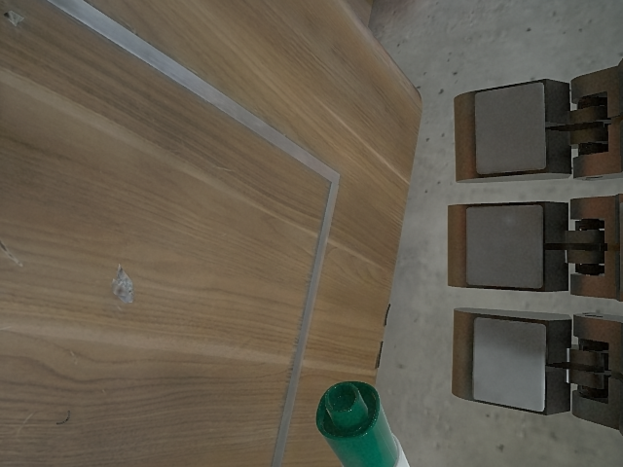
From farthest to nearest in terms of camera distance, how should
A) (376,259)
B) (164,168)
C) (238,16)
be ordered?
1. (376,259)
2. (238,16)
3. (164,168)

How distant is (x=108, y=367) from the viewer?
0.410 meters

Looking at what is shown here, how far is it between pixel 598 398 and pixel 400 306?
67.1 cm

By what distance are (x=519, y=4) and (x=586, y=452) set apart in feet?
2.446

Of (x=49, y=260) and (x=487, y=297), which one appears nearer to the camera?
(x=49, y=260)

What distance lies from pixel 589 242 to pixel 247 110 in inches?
17.38

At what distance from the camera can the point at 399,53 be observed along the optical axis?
3.207ft

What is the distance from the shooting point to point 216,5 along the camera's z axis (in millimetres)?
489

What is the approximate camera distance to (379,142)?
0.763 metres

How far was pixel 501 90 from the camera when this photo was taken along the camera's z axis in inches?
5.66

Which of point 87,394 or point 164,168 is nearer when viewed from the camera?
point 87,394

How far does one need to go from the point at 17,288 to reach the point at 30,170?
90mm

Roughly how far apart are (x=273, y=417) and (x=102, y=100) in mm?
416

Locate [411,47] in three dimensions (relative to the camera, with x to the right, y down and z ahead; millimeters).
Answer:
(208, -389, 964)

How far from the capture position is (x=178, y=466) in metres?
0.473

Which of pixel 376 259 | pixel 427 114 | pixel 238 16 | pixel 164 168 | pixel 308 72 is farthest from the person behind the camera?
pixel 427 114

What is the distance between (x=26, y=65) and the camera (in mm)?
350

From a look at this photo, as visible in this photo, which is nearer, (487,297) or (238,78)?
(238,78)

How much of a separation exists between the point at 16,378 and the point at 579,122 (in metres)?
0.401

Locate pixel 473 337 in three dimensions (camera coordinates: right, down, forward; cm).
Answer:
(5.3, 3.4, 15.1)

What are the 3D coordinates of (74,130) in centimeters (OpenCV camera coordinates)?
(-19.5, -8.4, 37.9)

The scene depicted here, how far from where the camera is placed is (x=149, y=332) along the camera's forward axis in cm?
44.1

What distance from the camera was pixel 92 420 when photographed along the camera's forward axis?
40.1 cm
